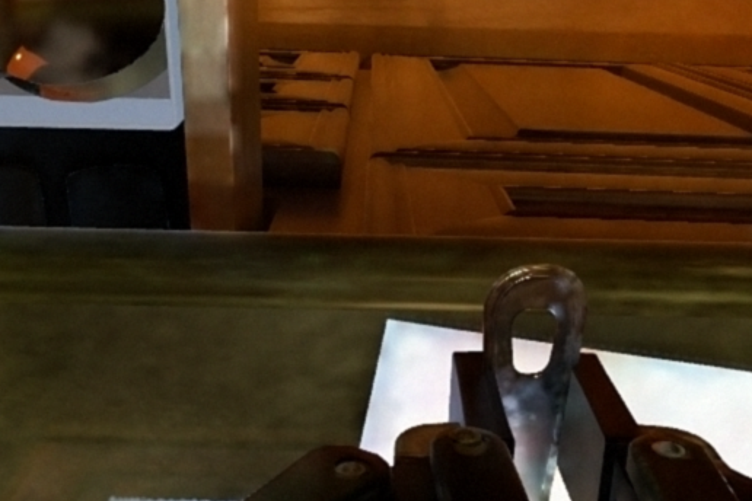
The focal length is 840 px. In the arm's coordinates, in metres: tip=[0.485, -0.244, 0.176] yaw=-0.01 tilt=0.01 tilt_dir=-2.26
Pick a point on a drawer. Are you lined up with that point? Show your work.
Drawer: at (213, 3)
Going straight down, the gripper lands at: (474, 273)
Gap right in the image ≈ -0.087 m
Gap up in the image ≈ 0.069 m
Image right, in the arm's axes = (cos(yaw), sin(yaw)) = (cos(-0.01), sin(-0.01)) = (1.000, -0.010)
Image up, in the arm's axes = (-sin(yaw), cos(yaw)) = (0.010, 1.000)
Move = gap right · image right + gap up · image up = -0.087 · (1.000, -0.010) + 0.069 · (0.010, 1.000) = (-0.086, 0.070) m
Target = tip + move = (0.485, -0.244) + (-0.086, 0.070) = (0.399, -0.174) m
Distance to move = √((-0.086)² + 0.070²) = 0.111 m
Lined up (within 0.02 m)? 0.111 ≥ 0.02, so no
